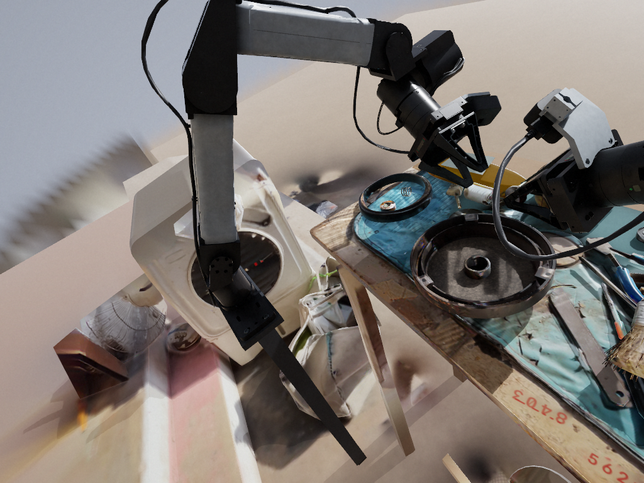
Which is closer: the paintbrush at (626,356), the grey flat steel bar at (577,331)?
the paintbrush
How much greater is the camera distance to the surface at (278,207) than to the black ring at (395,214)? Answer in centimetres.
61.1 centimetres
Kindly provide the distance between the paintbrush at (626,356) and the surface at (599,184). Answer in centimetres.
17.6 centimetres
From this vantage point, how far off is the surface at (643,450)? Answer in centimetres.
30.8 centimetres
